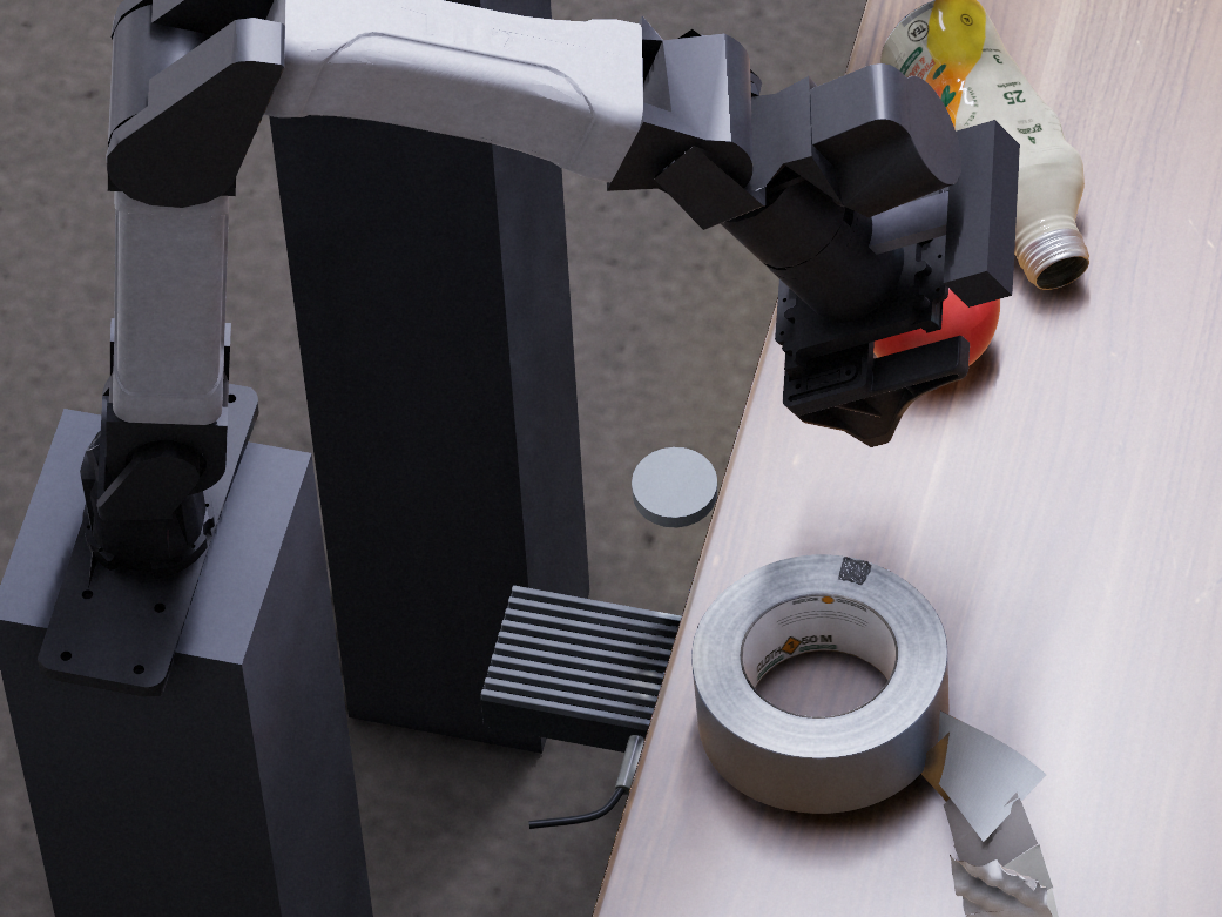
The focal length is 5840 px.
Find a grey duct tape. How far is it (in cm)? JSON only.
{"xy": [988, 826], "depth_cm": 300.0}
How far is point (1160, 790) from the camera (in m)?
3.039
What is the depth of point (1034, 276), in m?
3.195
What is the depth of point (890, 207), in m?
2.875
